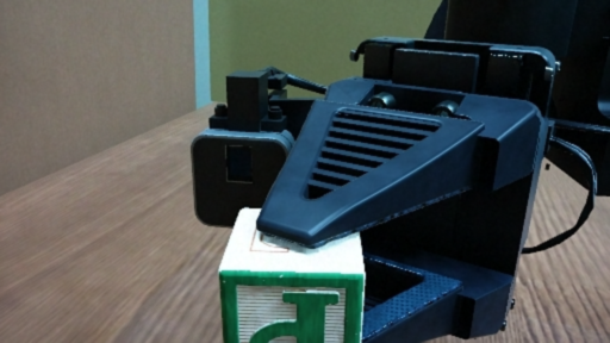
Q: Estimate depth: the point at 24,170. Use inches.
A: Approximately 22.9 inches.
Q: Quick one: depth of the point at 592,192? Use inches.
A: I'd say 7.8 inches.
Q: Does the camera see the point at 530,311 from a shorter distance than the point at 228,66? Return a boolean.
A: True
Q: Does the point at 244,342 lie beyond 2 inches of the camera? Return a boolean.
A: True
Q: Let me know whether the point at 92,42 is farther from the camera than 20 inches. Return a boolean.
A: True
